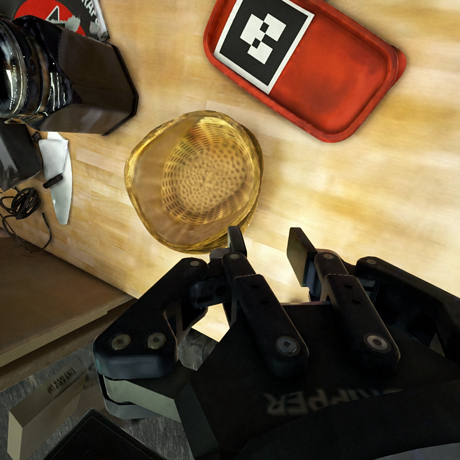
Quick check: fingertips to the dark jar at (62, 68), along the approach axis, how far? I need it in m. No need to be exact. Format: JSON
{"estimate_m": 0.24}
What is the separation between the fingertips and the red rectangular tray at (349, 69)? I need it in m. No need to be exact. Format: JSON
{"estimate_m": 0.27}
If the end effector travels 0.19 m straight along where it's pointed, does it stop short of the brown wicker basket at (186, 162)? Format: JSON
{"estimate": true}
